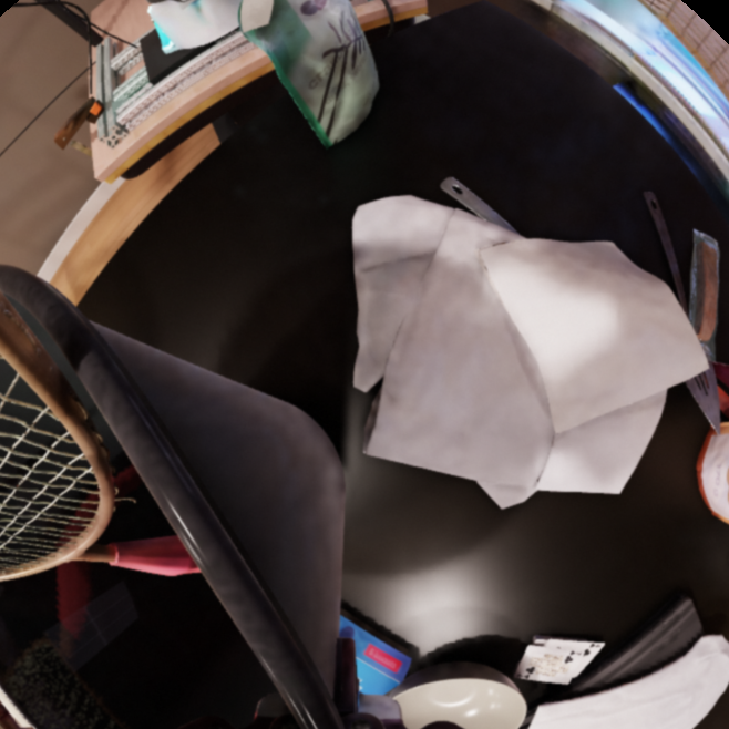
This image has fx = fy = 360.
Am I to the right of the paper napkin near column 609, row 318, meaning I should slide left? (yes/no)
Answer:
no
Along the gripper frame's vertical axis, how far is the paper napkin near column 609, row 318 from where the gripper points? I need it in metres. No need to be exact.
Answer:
up 0.15 metres
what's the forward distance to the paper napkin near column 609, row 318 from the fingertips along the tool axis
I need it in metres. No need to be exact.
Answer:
around 0.13 metres
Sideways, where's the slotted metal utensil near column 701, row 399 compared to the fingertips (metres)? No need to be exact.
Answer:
right 0.36 metres
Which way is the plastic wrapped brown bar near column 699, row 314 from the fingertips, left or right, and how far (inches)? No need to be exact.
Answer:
right 15 inches
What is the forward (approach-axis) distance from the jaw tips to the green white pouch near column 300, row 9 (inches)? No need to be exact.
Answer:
around 3 inches
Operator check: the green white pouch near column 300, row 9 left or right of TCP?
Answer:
left
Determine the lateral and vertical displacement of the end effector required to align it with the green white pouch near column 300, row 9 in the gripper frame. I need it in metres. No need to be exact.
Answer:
left 0.03 metres, up 0.41 metres
